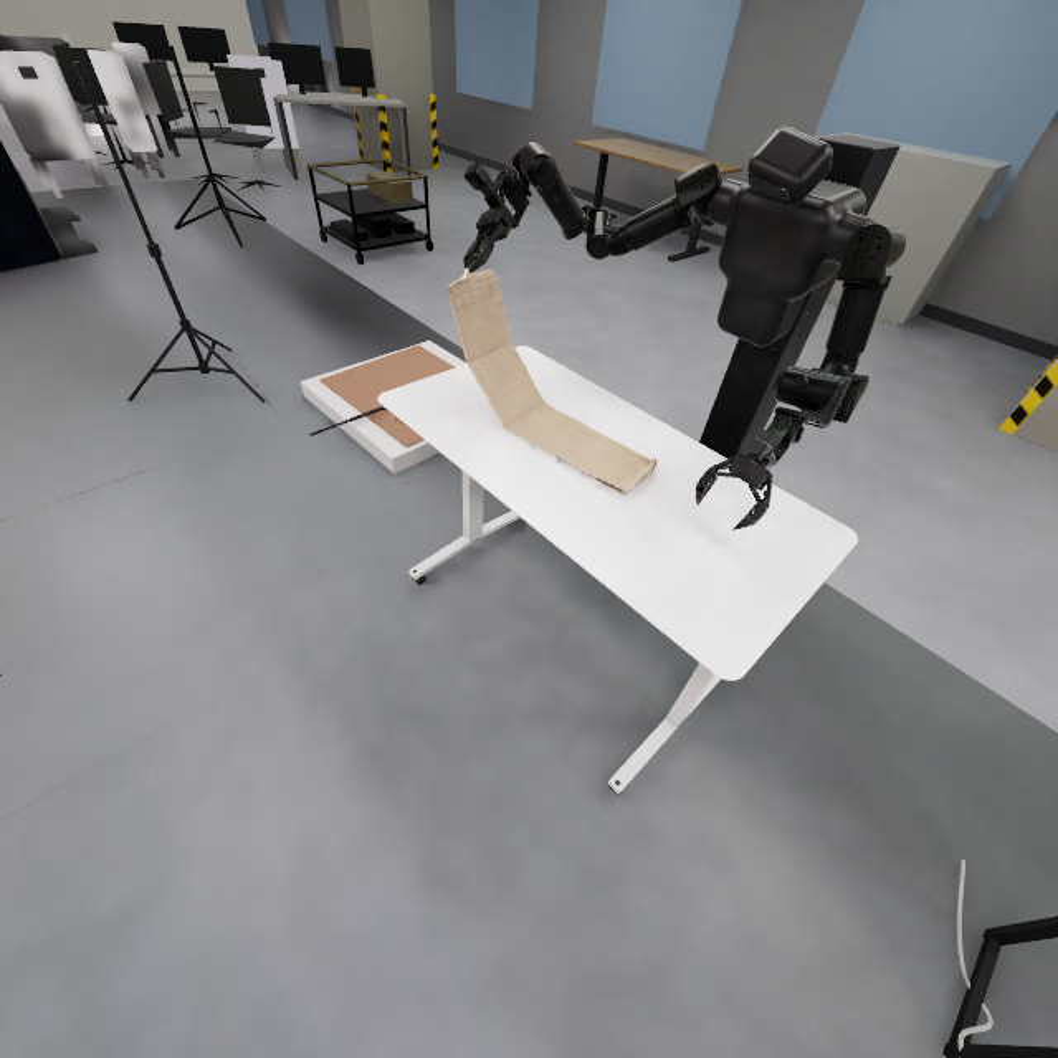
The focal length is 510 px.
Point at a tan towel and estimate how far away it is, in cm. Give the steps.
Position in the image: (485, 316)
Edges: (448, 291), (624, 495)
Apparent span = sqrt((624 - 448)^2 + (495 - 291)^2) = 269 px
Physical span: about 68.2 cm
Distance from the camera = focal length * physical span / apparent span = 510 * 68.2 / 269 = 129.3 cm
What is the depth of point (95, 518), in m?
2.102
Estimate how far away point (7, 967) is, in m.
1.146
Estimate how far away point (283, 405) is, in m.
2.764
